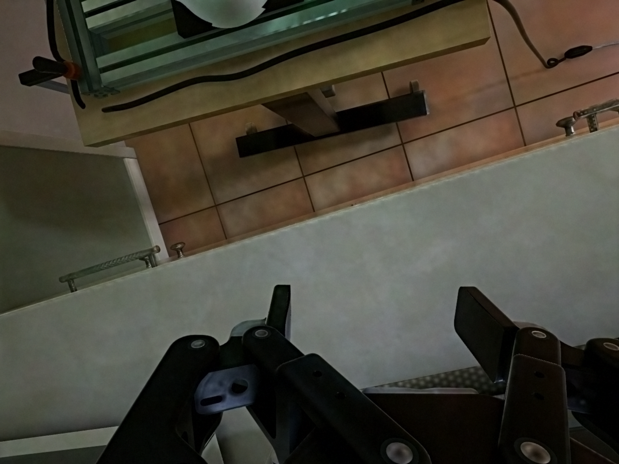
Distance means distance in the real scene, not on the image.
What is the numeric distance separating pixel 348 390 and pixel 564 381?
53 millimetres

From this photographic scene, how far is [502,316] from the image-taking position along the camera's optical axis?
132mm

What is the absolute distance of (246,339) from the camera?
11.2 centimetres

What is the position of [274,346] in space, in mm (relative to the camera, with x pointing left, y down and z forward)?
(10, 33, 108)

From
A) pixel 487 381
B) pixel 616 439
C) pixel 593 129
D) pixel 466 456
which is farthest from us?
pixel 593 129

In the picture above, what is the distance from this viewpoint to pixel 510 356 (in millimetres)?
123

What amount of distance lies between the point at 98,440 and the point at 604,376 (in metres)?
0.481

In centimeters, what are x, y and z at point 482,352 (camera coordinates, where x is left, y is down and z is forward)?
(-6.5, 4.5, 13.9)

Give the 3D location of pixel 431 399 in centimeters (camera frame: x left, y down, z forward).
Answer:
(-3.0, 4.1, 9.1)

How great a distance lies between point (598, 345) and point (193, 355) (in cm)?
12.0

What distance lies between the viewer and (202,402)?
108 mm

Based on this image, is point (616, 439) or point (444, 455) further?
point (616, 439)

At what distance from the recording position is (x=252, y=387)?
0.113 m

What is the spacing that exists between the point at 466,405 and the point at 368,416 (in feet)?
0.095

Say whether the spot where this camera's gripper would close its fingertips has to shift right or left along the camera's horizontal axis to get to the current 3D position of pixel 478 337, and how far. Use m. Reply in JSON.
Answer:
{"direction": "right", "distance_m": 0.037}

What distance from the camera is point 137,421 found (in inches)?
3.16

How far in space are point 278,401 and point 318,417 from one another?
0.066 feet

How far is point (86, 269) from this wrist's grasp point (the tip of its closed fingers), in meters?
0.595

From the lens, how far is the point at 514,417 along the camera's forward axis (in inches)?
3.03

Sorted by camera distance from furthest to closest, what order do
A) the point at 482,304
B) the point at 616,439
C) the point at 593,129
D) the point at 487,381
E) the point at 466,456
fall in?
the point at 593,129 > the point at 487,381 > the point at 482,304 > the point at 616,439 > the point at 466,456

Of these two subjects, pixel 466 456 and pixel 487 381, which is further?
pixel 487 381

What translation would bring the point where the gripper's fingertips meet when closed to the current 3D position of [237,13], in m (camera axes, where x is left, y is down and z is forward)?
(0.117, -0.300, 0.286)

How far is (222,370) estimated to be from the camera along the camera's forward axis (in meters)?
0.108

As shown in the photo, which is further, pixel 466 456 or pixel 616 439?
pixel 616 439

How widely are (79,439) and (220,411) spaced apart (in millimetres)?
438

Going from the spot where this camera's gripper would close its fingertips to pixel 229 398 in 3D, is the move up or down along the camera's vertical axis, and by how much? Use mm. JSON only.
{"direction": "down", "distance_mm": 20}

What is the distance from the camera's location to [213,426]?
0.359 ft
